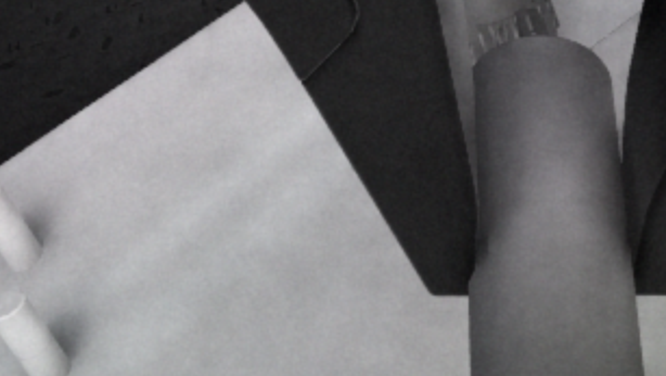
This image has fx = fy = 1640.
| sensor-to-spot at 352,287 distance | 302 millimetres |
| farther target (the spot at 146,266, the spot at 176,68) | The spot at 176,68 |
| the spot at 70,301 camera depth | 330 millimetres |
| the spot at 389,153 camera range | 124 millimetres |
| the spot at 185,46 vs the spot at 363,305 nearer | The spot at 363,305 |
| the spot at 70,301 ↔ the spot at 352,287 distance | 63 millimetres |
